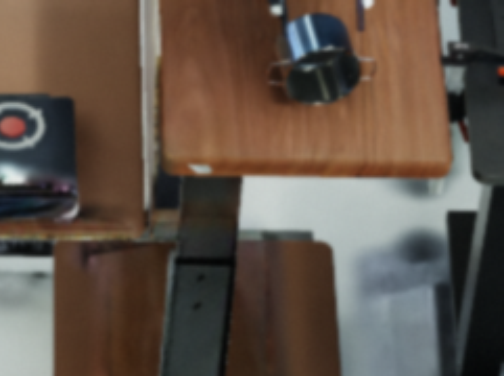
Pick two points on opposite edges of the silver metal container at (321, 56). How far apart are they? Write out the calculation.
True span ≈ 10.0 cm
Opposite edges: (284, 88), (348, 34)
Apparent span = √((348 − 284)² + (88 − 34)²) = 84 px
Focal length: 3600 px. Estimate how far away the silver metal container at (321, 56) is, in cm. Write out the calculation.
Distance = focal length × true span ÷ apparent span = 3600 × 10.0 ÷ 84 = 428.6 cm
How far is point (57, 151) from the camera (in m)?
4.480
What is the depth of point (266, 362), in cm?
506.5
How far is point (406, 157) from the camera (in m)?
4.346
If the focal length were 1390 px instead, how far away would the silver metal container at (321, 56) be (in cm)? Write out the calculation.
Distance = focal length × true span ÷ apparent span = 1390 × 10.0 ÷ 84 = 165.5 cm
